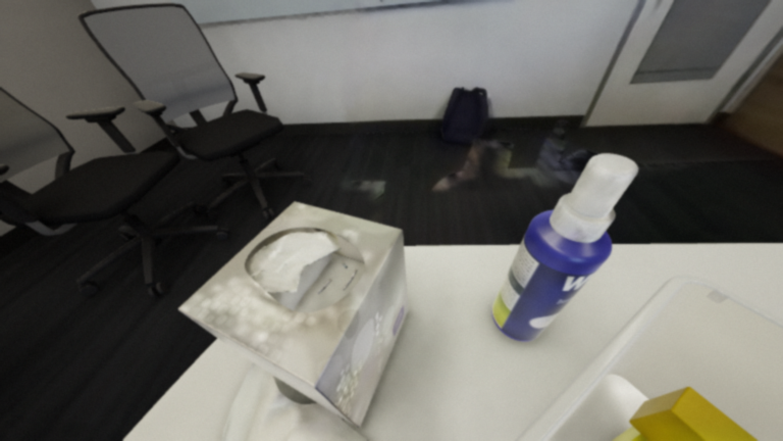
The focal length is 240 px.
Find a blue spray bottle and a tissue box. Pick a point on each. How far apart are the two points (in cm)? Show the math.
Blue spray bottle: at (561, 261), depth: about 16.0 cm
Tissue box: at (299, 327), depth: about 14.0 cm
Offset across the image: about 16.7 cm
Depth offset = 16.0 - 14.0 = 2.0 cm
Distance = sqrt(offset across the image^2 + depth offset^2) = sqrt(16.7^2 + 2.0^2) = 16.8 cm
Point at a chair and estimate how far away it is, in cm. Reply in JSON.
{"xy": [212, 138], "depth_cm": 130.0}
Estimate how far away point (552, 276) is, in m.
0.171
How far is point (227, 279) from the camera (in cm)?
17.0
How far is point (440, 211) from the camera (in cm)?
149.4
